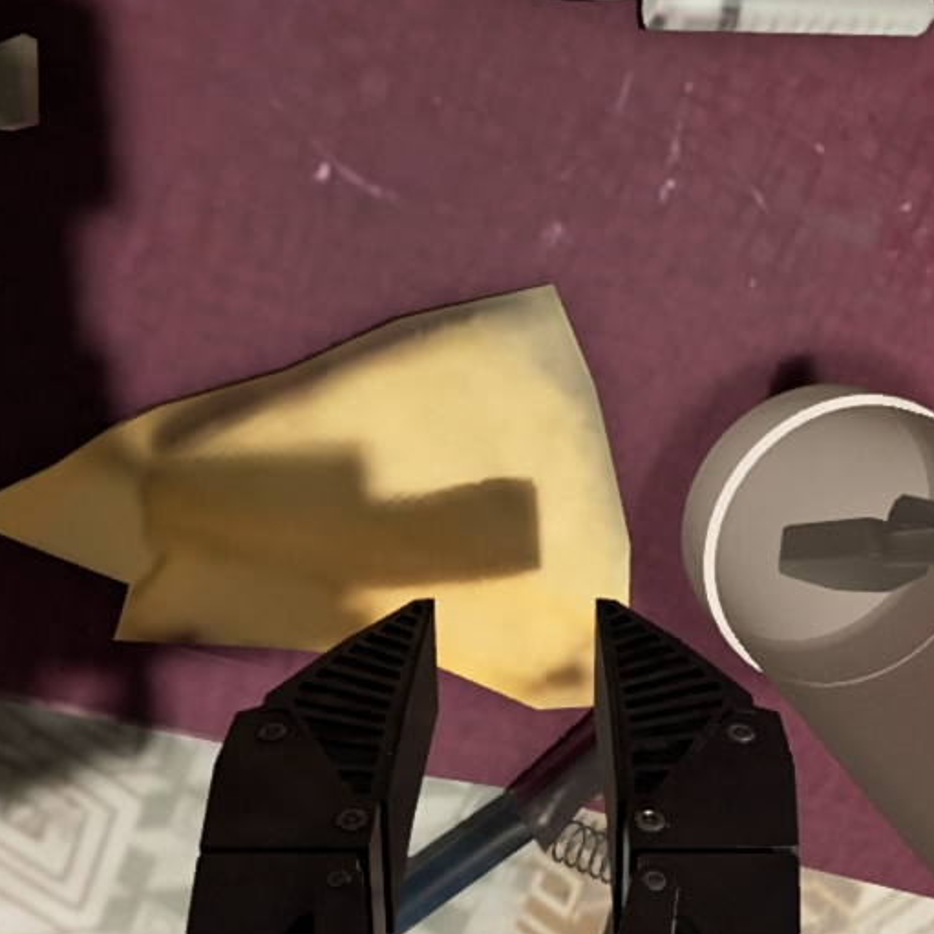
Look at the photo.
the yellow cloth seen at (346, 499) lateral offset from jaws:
2.0 in left
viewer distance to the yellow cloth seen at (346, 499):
10.9 in
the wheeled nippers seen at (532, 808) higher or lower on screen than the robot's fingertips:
lower
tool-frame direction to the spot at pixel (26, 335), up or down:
up
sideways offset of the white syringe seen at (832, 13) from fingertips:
3.5 in right
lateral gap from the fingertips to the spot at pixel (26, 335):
5.3 in left
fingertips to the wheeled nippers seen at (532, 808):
5.3 in
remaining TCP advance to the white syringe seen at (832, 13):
4.4 in
